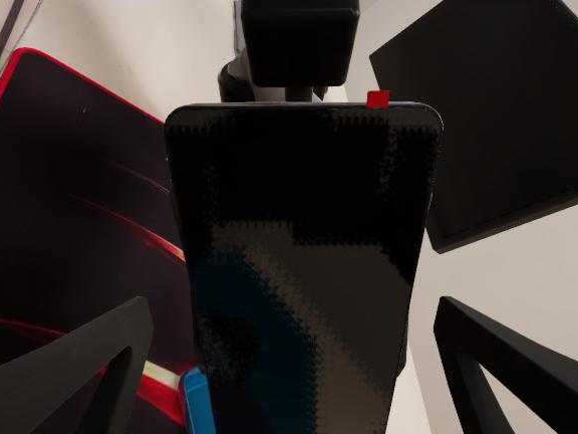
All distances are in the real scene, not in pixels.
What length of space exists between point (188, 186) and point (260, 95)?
0.146 metres

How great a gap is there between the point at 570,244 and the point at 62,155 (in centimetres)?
192.6

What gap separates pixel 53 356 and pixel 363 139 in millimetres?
86

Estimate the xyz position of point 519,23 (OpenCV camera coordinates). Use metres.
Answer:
(0.375, -0.315, 0.591)

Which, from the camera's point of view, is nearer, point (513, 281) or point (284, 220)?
point (284, 220)

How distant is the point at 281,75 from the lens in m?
0.151

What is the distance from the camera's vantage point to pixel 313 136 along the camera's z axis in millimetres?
95

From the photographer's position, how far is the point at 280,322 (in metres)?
0.126

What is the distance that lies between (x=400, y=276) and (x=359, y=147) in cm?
4.6

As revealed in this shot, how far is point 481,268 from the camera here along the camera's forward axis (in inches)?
70.42

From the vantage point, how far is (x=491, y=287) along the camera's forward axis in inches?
68.02

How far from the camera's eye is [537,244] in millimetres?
1667

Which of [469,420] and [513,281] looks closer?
[469,420]

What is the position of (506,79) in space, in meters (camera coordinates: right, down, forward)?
(0.341, -0.215, 0.569)

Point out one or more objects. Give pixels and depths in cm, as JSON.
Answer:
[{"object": "black phone", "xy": [262, 233], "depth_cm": 10.9}]

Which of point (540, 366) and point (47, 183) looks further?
point (47, 183)

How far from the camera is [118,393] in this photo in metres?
0.094

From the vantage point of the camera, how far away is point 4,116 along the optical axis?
252 millimetres
